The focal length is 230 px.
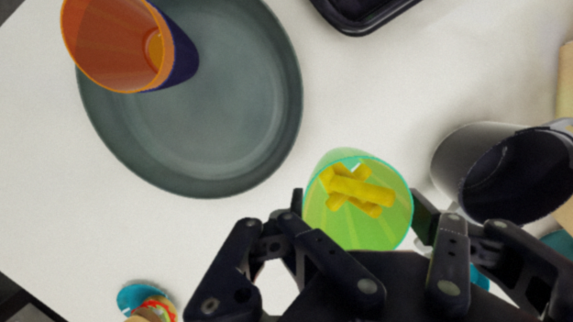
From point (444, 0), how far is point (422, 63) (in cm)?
6.4

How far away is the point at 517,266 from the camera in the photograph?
9.8 centimetres

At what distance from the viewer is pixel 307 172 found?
1.065ft

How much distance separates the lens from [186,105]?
0.303m

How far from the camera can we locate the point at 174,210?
357mm

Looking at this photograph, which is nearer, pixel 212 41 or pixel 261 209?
pixel 212 41

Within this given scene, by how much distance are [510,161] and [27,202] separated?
0.693m

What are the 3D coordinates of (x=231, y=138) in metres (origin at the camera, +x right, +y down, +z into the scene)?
(-0.071, -0.028, 0.311)

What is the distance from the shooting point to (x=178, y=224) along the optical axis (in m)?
0.364

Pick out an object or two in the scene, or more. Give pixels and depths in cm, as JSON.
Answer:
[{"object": "orange cup", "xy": [136, 47], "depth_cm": 25.7}, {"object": "dark cup", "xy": [183, 52], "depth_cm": 22.6}, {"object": "small blue plate", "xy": [128, 300], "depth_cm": 41.1}, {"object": "toy hamburger", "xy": [150, 321], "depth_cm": 35.8}, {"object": "toy chip", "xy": [385, 198], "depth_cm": 15.5}]

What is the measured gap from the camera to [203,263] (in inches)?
15.14

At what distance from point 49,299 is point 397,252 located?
0.619m

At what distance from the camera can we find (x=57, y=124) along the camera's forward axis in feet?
1.080

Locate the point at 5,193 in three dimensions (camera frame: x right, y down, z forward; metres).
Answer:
(-0.417, 0.050, 0.367)

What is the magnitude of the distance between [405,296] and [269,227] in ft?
0.228

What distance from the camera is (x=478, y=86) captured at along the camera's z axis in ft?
0.909

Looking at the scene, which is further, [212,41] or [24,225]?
[24,225]

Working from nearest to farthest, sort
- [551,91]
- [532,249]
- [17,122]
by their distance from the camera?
[532,249]
[551,91]
[17,122]
